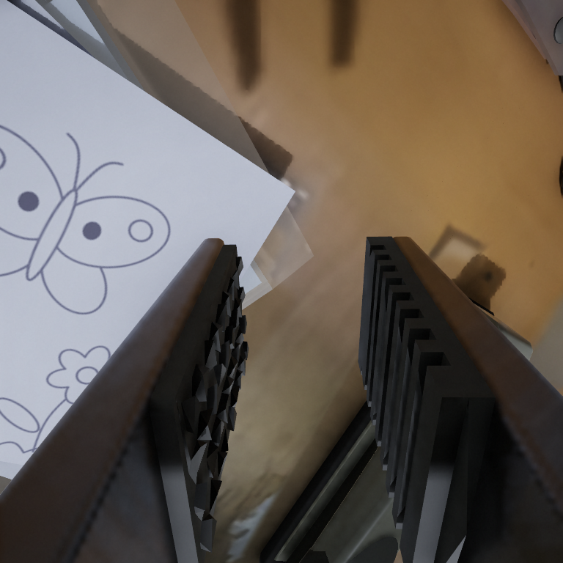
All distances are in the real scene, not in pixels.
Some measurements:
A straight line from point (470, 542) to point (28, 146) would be 11.6 cm long.
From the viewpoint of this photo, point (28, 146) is 10.2 cm away.
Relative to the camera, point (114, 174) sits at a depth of 11.0 cm.
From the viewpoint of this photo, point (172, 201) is 11.8 cm away.
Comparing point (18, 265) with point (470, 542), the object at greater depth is point (18, 265).
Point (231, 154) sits 11.8 cm from the camera.
